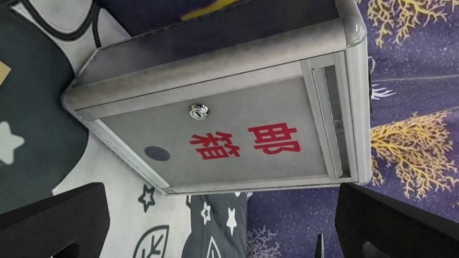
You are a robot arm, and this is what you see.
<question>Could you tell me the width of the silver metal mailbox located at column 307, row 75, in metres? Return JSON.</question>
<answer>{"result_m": 0.273}</answer>
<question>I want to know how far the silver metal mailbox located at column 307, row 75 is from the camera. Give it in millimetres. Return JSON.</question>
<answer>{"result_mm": 201}</answer>
